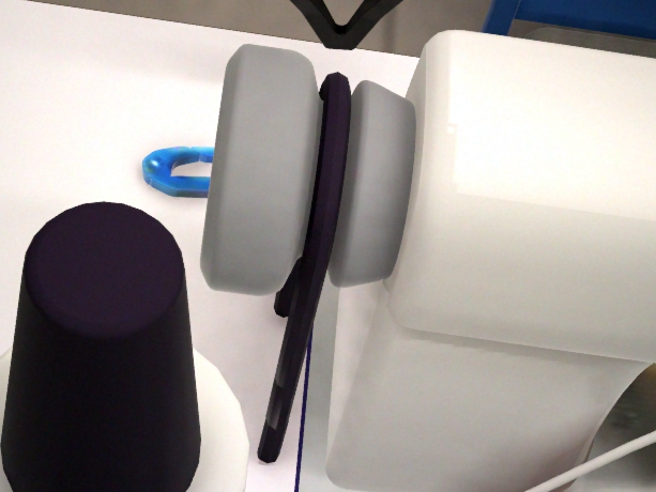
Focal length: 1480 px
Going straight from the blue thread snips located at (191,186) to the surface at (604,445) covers 23.3 cm.
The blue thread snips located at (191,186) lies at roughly 72.3 cm from the camera.
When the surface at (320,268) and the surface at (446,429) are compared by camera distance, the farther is the surface at (446,429).
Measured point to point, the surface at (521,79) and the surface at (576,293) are 7.7 cm apart.
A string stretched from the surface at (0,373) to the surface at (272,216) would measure 10.9 cm.
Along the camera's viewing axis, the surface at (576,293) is 51.5 cm out.
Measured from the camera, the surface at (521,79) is 51.6 cm away.
